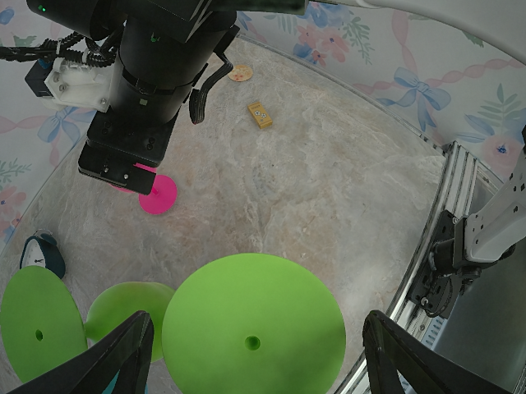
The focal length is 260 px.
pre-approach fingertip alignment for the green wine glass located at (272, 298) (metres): right by 0.006, up by 0.010
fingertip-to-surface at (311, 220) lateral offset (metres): right by 0.091
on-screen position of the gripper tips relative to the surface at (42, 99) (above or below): below
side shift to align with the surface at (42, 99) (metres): left by 0.194
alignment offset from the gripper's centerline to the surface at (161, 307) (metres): left by 0.080, down by 0.074
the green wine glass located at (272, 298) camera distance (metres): 0.096
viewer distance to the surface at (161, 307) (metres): 0.187
